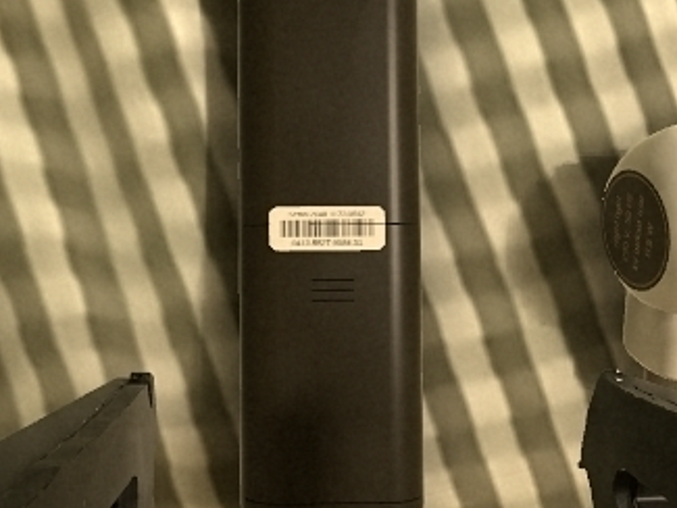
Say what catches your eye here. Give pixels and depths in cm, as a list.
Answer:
- long black case [326,71]: 16.1 cm

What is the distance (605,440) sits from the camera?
0.312 ft

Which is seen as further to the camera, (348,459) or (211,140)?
(211,140)

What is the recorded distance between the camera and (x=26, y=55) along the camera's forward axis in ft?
0.614

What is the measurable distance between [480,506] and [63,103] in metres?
0.146

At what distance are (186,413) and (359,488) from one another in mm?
51

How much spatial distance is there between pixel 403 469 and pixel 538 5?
0.380 feet

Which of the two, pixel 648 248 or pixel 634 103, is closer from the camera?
pixel 648 248

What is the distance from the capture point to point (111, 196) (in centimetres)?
18.5

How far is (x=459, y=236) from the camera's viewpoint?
185 mm

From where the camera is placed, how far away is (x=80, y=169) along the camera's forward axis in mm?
186

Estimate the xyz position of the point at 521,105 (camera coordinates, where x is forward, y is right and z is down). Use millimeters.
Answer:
(185, 45, -36)

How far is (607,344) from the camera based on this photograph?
0.187 metres

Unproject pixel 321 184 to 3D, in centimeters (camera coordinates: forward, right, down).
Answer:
(16.1, -0.4, -1.5)

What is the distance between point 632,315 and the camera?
0.174 m

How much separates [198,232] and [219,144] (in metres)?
0.022

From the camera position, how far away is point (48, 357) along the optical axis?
187 mm
